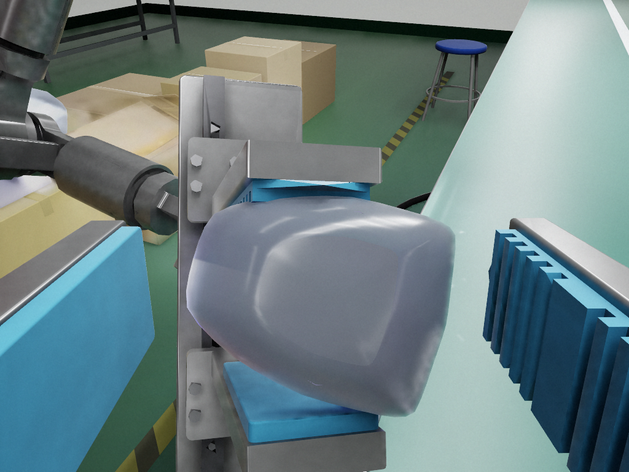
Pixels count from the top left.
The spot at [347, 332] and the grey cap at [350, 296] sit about 0.5 cm from each other.
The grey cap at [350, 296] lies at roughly 6.9 cm from the camera.
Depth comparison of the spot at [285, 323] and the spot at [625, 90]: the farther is the spot at [625, 90].
